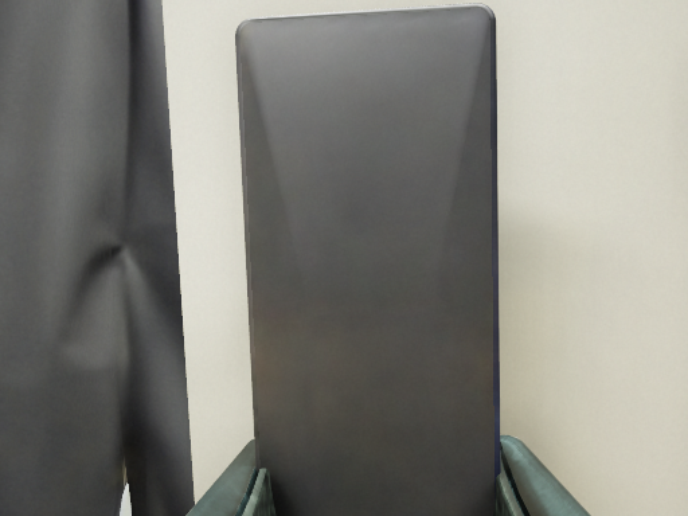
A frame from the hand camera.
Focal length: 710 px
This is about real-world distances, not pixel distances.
Between the point at (149,376) and the point at (112,354), the distance is 7 cm.
From the look of it, the point at (28,356) is 94 cm from the camera.
From where the picture was taken, the point at (149,376) is about 102 cm away.
Along the camera's viewing axis, the point at (563,62) is 11 cm out.
The camera sees the point at (594,406) at a depth of 11 cm.
Relative to the camera, the point at (421,211) sits at a depth of 8 cm.
